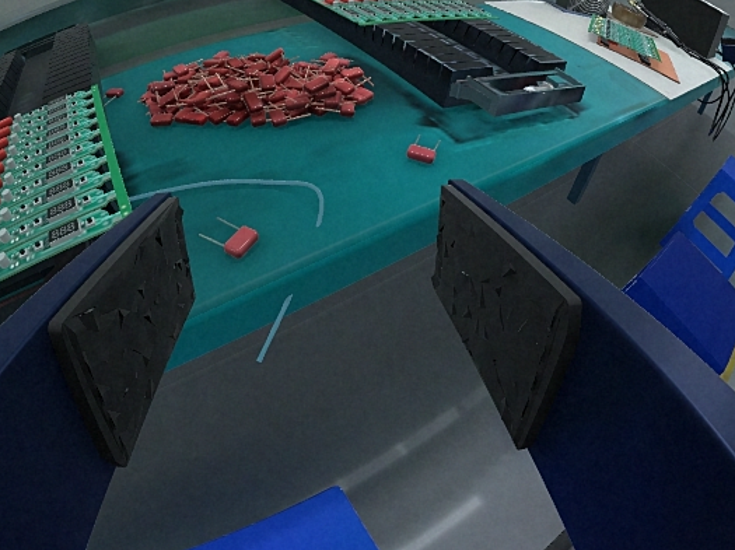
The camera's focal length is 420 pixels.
- Could you figure out which of the green circuit board panel at (436, 6) and the spot at (717, 343) is farther away?
[a] the spot at (717, 343)
[b] the green circuit board panel at (436, 6)
- a
- Could you figure out which of the spot at (118, 196) and the black slotted rack at (517, 86) is farther away?
[a] the spot at (118, 196)
[b] the black slotted rack at (517, 86)
- b
- Could you figure out which of the spot at (161, 254) and the spot at (88, 442) is farther away?
[a] the spot at (161, 254)
[b] the spot at (88, 442)
- a
- Could you figure out which of the spot at (466, 223) and the spot at (91, 27) is farther away?
[a] the spot at (91, 27)
[b] the spot at (466, 223)
- a
- i need the depth for the spot at (9, 231)
[a] 40.9 centimeters
[b] 23.8 centimeters
[c] 13.8 centimeters
[d] 8.0 centimeters
- c
